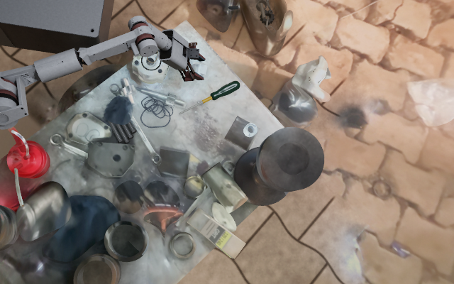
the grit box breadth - 5 cm
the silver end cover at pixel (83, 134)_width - 10 cm
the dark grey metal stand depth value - 114 cm
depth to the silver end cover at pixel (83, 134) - 137 cm
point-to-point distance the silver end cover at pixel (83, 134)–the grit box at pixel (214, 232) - 47 cm
